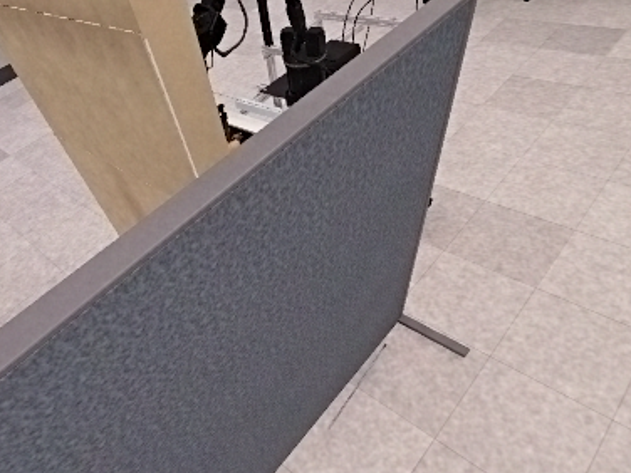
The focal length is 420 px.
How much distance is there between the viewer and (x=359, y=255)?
799 mm

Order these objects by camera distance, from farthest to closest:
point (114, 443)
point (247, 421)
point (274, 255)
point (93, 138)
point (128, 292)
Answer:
point (93, 138) → point (247, 421) → point (274, 255) → point (114, 443) → point (128, 292)

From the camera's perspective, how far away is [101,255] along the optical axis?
362 millimetres

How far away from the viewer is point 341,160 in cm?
58.5

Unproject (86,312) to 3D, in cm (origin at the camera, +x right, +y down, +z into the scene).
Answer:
(-20.1, 6.8, 33.1)

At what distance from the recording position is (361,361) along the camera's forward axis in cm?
119.2

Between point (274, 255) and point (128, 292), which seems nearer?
point (128, 292)

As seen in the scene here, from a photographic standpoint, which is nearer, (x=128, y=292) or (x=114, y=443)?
(x=128, y=292)

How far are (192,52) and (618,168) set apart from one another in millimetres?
1724

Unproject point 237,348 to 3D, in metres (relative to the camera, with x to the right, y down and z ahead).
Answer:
(-0.118, 0.165, 0.569)

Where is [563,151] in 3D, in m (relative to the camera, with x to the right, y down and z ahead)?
(0.950, -0.299, 1.874)

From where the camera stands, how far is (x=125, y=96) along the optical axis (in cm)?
66.0

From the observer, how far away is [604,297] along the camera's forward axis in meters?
1.350

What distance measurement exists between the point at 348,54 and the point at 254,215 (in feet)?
2.363

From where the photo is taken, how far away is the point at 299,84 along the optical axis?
1.016m

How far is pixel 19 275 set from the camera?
1.655 meters

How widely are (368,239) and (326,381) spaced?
41.6 centimetres

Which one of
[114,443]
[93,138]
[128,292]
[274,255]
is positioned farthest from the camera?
[93,138]

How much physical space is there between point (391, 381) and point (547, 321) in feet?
1.644

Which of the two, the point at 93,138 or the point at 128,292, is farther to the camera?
the point at 93,138

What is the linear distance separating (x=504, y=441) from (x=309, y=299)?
730 mm

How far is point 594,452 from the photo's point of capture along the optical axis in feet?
3.366

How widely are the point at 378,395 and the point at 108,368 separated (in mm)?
933
